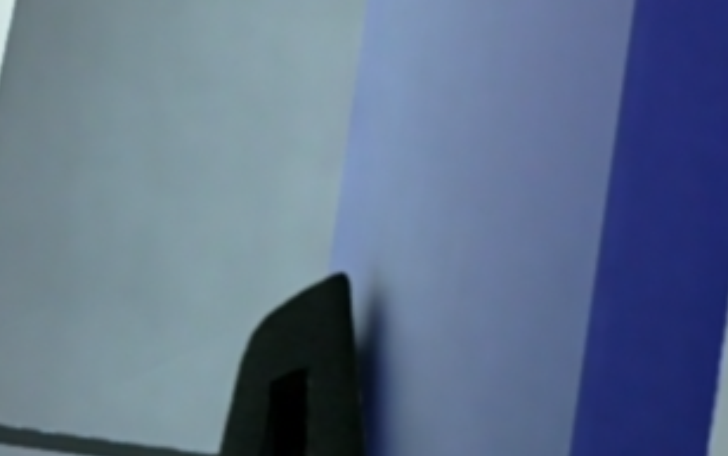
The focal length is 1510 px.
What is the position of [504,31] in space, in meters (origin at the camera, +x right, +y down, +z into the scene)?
(0.006, -0.008, 0.065)

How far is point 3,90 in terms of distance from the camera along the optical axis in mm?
313

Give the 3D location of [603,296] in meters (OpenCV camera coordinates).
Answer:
(0.007, 0.002, 0.043)

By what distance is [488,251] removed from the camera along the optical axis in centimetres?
6.2

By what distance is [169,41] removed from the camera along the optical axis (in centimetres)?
32.1

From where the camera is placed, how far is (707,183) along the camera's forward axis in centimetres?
4.3

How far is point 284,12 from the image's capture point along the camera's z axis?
1.072 ft

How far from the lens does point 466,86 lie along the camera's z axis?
0.246 feet

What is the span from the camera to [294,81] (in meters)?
0.32

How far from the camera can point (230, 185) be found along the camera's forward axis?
31.2cm

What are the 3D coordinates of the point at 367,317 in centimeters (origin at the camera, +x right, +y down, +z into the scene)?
(0.0, 0.7, 11.2)

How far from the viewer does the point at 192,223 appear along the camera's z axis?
1.010 ft
